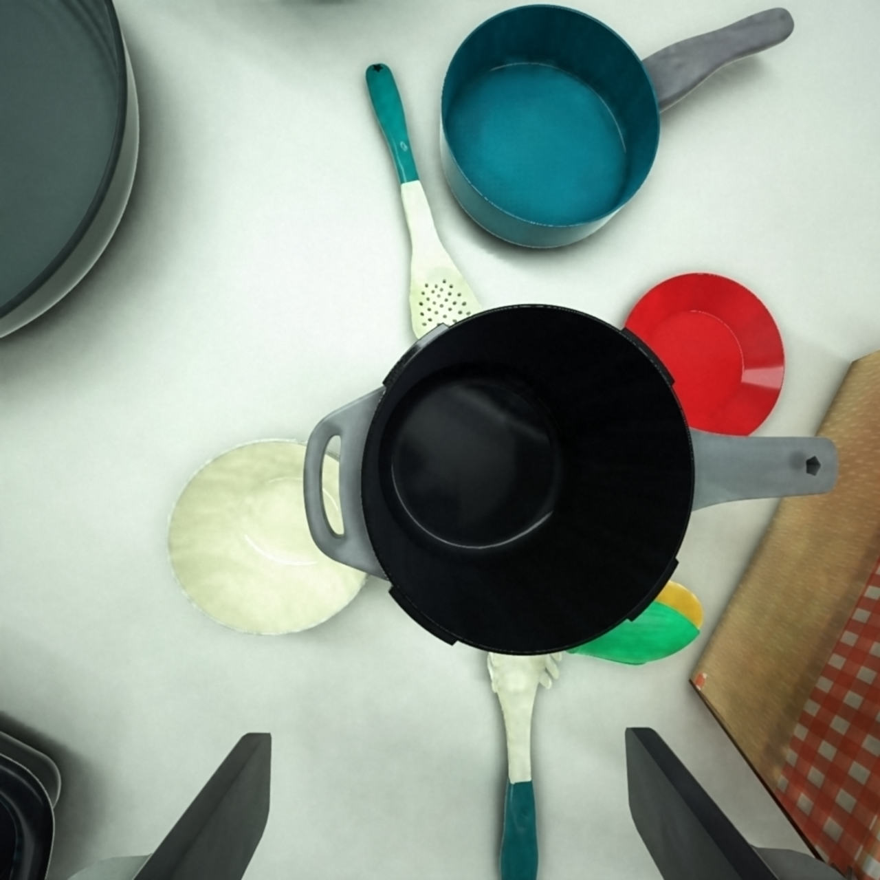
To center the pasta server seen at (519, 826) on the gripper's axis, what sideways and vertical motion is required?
Right: 4 centimeters and down: 11 centimeters.

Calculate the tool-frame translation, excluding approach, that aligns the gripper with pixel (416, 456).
Move 1 centimeter to the left and 8 centimeters up.

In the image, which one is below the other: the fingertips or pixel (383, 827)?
Pixel (383, 827) appears below the fingertips in the image.

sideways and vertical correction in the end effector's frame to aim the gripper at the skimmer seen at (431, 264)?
Left: 1 centimeter and up: 19 centimeters.

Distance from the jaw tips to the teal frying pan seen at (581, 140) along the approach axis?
8 centimeters.

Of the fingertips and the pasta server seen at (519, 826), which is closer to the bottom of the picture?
The pasta server seen at (519, 826) is nearer the bottom of the picture than the fingertips.

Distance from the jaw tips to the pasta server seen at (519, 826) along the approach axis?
10 centimeters.

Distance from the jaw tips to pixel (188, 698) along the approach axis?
9 centimeters.

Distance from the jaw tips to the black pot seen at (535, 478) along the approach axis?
10 centimeters.

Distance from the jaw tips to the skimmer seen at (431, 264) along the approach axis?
8 centimeters.

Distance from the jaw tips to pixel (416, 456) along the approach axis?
8 centimeters.

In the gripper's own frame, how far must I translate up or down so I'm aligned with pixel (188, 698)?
The gripper's vertical error to pixel (188, 698), expressed in its own frame, is 4 centimeters down.

